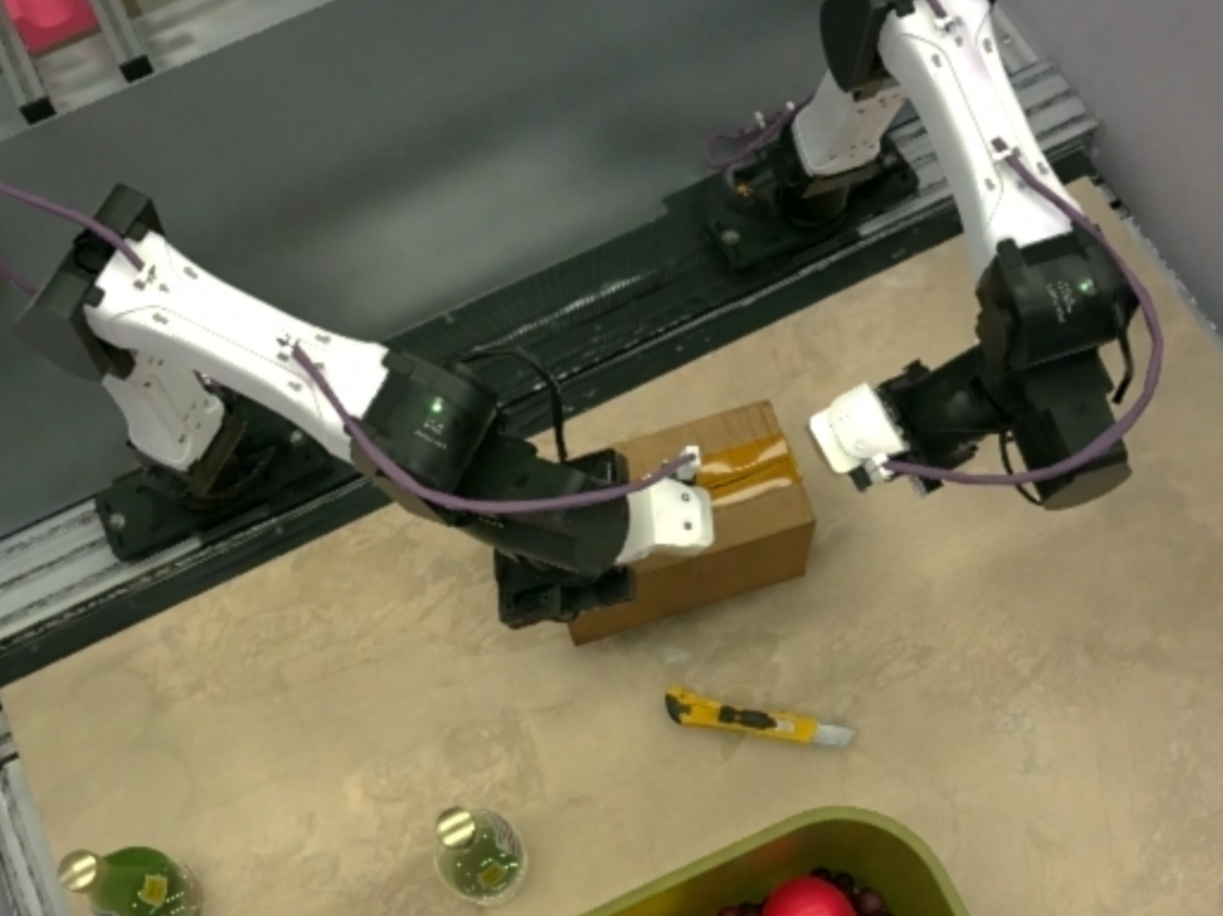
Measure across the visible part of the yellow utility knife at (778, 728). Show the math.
Actual size ≈ 15.1 cm
Edges: (665, 703), (846, 743)
Apparent size = sqrt((846 - 665)^2 + (743 - 703)^2) = 185 px
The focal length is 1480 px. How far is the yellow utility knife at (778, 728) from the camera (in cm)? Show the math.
Depth = focal length * actual size / apparent size = 1480 * 15.1 / 185 = 120.8 cm
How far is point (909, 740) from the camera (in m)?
1.213
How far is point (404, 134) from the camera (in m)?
1.471
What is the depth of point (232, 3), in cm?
154.8
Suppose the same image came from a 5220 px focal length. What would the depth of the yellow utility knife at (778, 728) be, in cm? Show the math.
Depth = focal length * actual size / apparent size = 5220 * 15.1 / 185 = 426.1 cm
